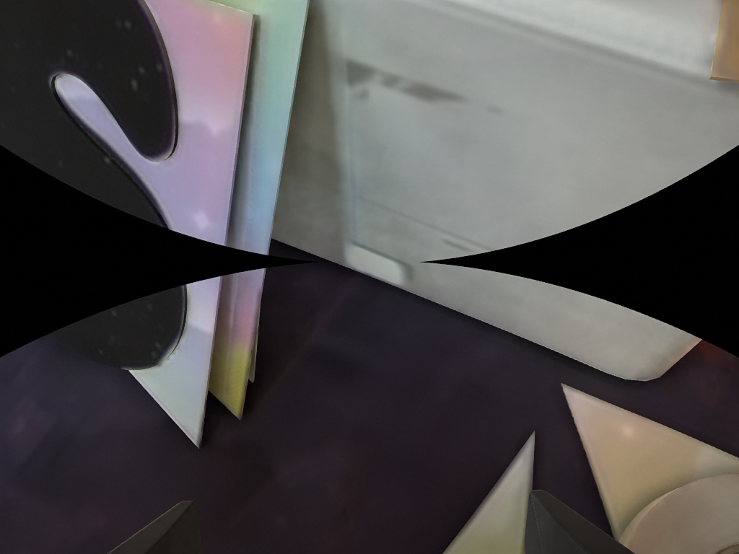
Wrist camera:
Question: Camera distance of the surface at (87,73)?
Answer: 231 millimetres.

Question: Given the surface at (646,457) and the surface at (600,40), return the one closer to the camera.
Answer: The surface at (600,40).

Question: The surface at (618,306) is it farther from camera than the surface at (540,347)? (yes/no)
Answer: No.

Question: Quick one: depth of the surface at (591,265)?
Answer: 18 millimetres.

Question: From the camera, how far is the surface at (319,350)?
Answer: 337 millimetres.

Question: Can you measure the surface at (87,73) to the surface at (618,306)?
Answer: 230 millimetres.

